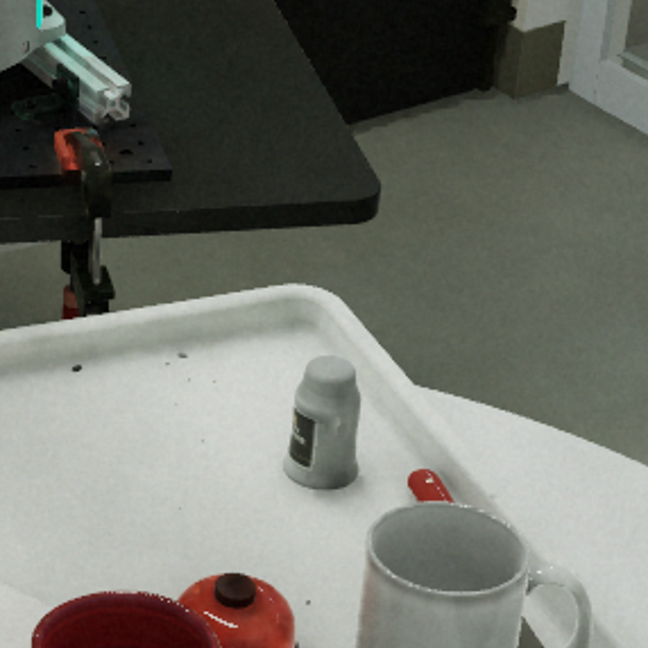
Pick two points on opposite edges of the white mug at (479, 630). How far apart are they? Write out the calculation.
Physical span ≈ 12.2 cm
Edge pixels: (358, 617), (591, 643)
Apparent span = √((591 − 358)² + (643 − 617)²) = 234 px
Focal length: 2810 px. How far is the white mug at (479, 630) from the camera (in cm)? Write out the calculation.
Depth = focal length × physical span ÷ apparent span = 2810 × 12.2 ÷ 234 = 146.5 cm
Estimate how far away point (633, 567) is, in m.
1.558
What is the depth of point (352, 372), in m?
1.583
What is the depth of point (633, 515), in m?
1.602
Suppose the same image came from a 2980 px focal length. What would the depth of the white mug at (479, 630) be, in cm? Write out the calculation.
Depth = focal length × physical span ÷ apparent span = 2980 × 12.2 ÷ 234 = 155.4 cm
